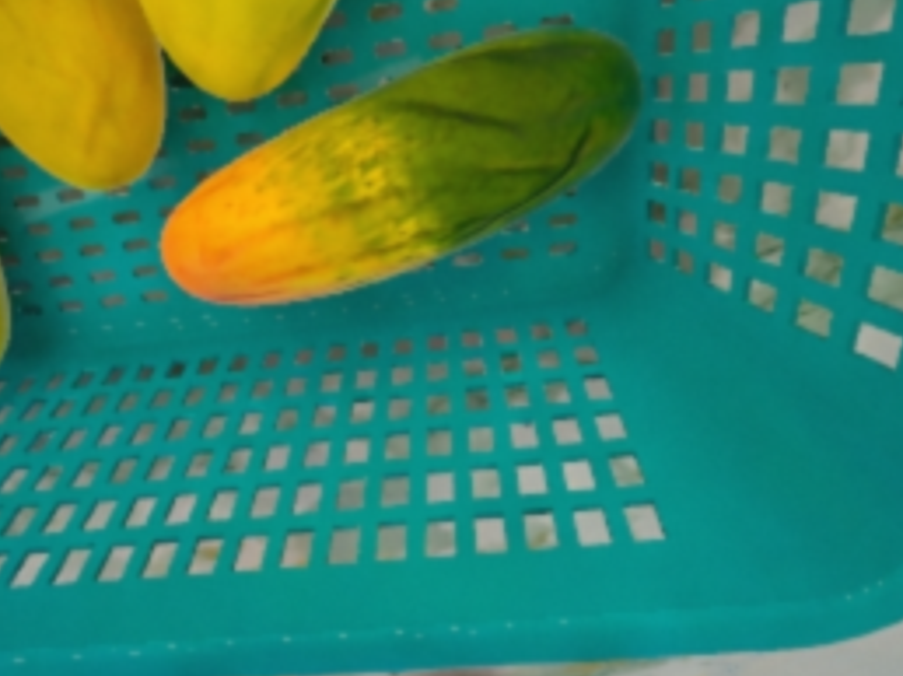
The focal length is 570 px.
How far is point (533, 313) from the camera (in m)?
0.178
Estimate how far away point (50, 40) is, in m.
0.119
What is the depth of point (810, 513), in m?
0.109
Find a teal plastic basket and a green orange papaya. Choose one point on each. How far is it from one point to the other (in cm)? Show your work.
Teal plastic basket: pixel (862, 506), depth ≈ 10.3 cm
Green orange papaya: pixel (386, 162), depth ≈ 12.0 cm
Offset in the image plane ≈ 11.0 cm
Depth offset = 12.0 - 10.3 = 1.7 cm
Straight-line distance = √(offset in the image plane² + depth offset²) = √(11.0² + 1.7²) = 11.1 cm
